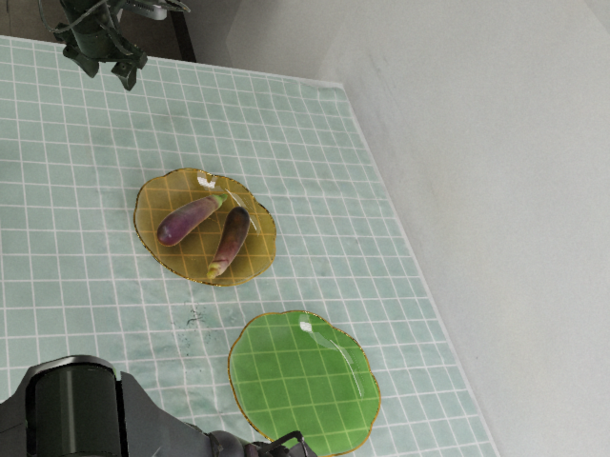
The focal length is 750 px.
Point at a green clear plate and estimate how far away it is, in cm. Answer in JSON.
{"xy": [316, 378], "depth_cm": 118.1}
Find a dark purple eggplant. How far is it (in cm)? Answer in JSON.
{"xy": [221, 261], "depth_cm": 121.0}
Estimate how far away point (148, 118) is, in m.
1.407
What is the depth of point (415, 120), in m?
1.498
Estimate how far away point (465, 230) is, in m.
1.351
